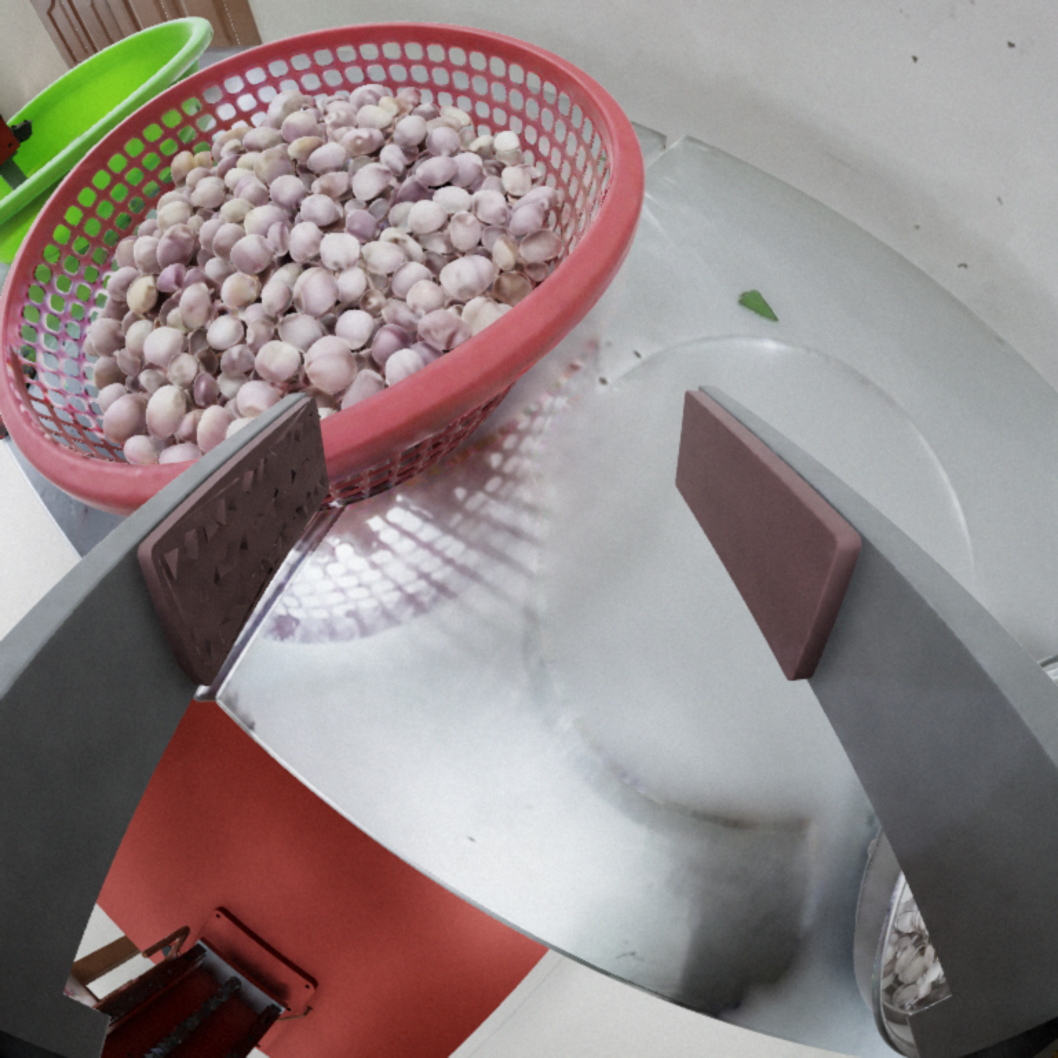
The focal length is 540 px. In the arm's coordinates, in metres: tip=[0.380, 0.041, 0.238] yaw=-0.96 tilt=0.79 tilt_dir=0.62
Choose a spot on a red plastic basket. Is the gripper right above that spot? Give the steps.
Red plastic basket: at (593, 274)
Going straight down, the gripper lands at: (517, 596)
Gap right in the picture ≈ 0.032 m
Gap up in the picture ≈ 0.102 m
Picture right, in the arm's axes = (cos(yaw), sin(yaw)) = (cos(-0.96), sin(-0.96)) = (0.574, -0.819)
Picture up, in the arm's axes = (-sin(yaw), cos(yaw)) = (0.819, 0.574)
Move = gap right * picture right + gap up * picture up = 0.032 * (0.574, -0.819) + 0.102 * (0.819, 0.574) = (0.102, 0.032) m
Goal = tip + move = (0.380, 0.041) + (0.102, 0.032) = (0.482, 0.073) m
Length of the move = sqrt(0.102^2 + 0.032^2) = 0.107 m
Lined up (within 0.02 m)? 0.107 >= 0.02, so no
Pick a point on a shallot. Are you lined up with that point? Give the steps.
Shallot: at (347, 248)
Going straight down, the gripper lands at: (517, 596)
Gap right in the picture ≈ -0.088 m
Gap up in the picture ≈ 0.172 m
Picture right, in the arm's axes = (cos(yaw), sin(yaw)) = (cos(-0.96), sin(-0.96)) = (0.574, -0.819)
Picture up, in the arm's axes = (-sin(yaw), cos(yaw)) = (0.819, 0.574)
Move = gap right * picture right + gap up * picture up = -0.088 * (0.574, -0.819) + 0.172 * (0.819, 0.574) = (0.090, 0.171) m
Goal = tip + move = (0.380, 0.041) + (0.090, 0.171) = (0.470, 0.212) m
Length of the move = sqrt(0.090^2 + 0.171^2) = 0.193 m
Lined up (within 0.02 m)? 0.193 >= 0.02, so no
